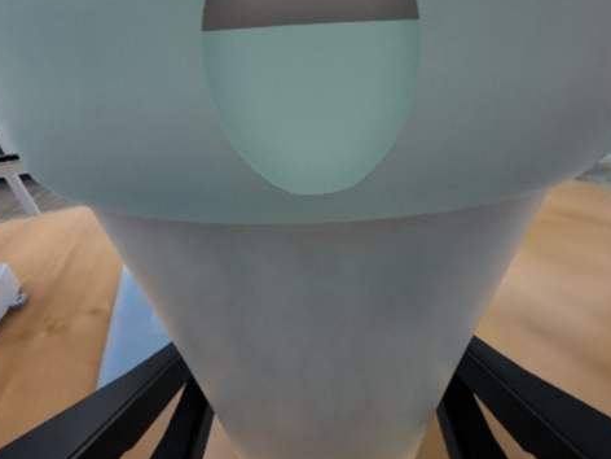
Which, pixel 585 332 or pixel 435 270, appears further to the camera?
pixel 585 332

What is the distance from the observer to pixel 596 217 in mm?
325

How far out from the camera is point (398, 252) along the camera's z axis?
0.082 ft

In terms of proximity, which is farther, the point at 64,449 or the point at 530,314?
the point at 530,314

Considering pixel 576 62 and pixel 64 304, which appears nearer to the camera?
pixel 576 62

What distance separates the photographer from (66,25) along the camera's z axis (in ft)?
0.051

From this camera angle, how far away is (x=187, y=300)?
0.033 meters

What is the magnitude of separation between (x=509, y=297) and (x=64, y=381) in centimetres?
35.2

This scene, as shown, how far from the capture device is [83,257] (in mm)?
359

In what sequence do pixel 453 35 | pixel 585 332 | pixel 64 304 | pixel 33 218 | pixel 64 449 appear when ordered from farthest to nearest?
pixel 33 218, pixel 64 304, pixel 585 332, pixel 64 449, pixel 453 35

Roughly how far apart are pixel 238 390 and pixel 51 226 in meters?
0.594

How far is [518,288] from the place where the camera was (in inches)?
9.14

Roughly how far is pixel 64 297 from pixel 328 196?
37.5 cm

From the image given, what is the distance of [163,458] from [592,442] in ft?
0.316

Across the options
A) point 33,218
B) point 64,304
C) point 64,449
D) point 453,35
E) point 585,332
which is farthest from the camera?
point 33,218

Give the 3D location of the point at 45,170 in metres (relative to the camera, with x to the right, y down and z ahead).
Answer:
(-0.022, -0.005, 0.024)

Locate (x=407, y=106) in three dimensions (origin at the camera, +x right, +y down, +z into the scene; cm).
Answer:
(0.7, -0.8, 1.8)

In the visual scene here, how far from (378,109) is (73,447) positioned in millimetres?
67

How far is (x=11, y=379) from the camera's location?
0.670 feet

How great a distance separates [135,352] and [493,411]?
230mm

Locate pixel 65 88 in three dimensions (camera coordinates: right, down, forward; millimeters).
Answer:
(-15, -9, 18)

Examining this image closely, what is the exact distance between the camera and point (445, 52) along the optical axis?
14 millimetres

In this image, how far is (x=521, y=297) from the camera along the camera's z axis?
22.3 cm
